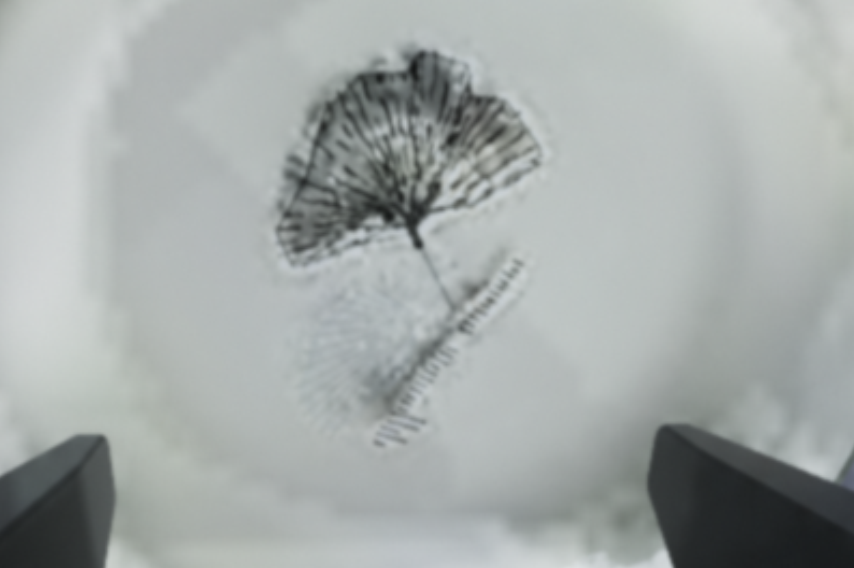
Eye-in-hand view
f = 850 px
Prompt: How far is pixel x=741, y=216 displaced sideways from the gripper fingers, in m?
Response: right 0.071

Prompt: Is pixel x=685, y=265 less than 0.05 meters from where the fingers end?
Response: No

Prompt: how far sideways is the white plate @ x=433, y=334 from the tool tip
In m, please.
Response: right 0.012

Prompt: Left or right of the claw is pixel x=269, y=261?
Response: left

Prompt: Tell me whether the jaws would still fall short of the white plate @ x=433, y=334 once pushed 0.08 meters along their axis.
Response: No

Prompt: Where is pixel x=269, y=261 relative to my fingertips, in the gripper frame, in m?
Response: left 0.017, up 0.016, forward 0.045

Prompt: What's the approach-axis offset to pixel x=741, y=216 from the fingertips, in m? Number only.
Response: 0.045

